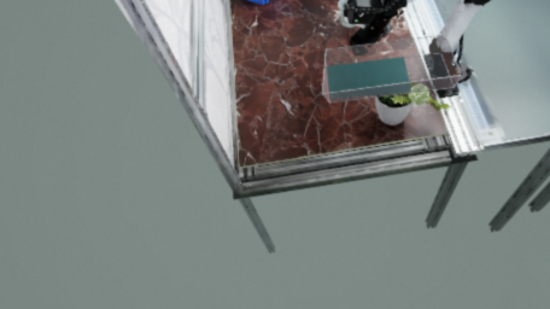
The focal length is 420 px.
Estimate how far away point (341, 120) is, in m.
1.45
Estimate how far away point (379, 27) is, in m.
1.24
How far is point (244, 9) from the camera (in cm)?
180.1
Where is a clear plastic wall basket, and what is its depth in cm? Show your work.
Pixel: (421, 58)
Endpoints: (323, 76), (455, 60)
Size in the image = √((455 - 323)² + (76 - 60)²) = 133 px
True size ≈ 33.2 cm
Distance from the camera = focal length × true size / size in the image = 420 × 33.2 / 133 = 104.8 cm
